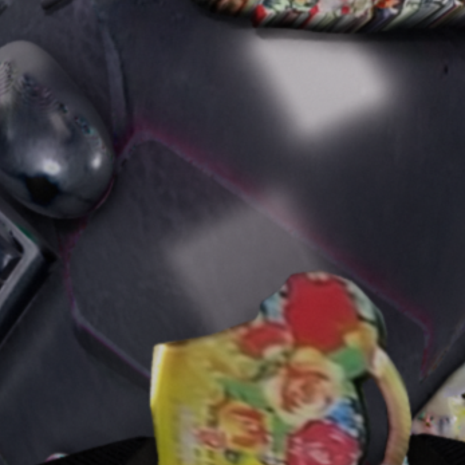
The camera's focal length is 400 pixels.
> Quick sanity check: is the computer mouse near column 28, row 115 closer than 10 inches to the end effector tips? True or false?
true
